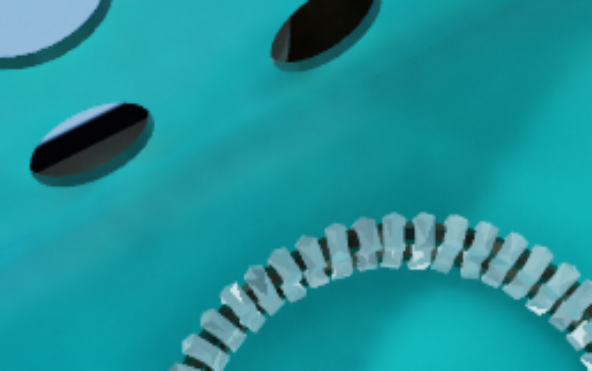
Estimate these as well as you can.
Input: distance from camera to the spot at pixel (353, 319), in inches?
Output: 5 inches
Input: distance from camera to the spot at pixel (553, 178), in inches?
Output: 5 inches
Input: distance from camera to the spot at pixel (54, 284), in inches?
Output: 5 inches
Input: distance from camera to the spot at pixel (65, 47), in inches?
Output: 4 inches
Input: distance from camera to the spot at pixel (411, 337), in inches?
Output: 5 inches
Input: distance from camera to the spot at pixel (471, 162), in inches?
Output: 5 inches
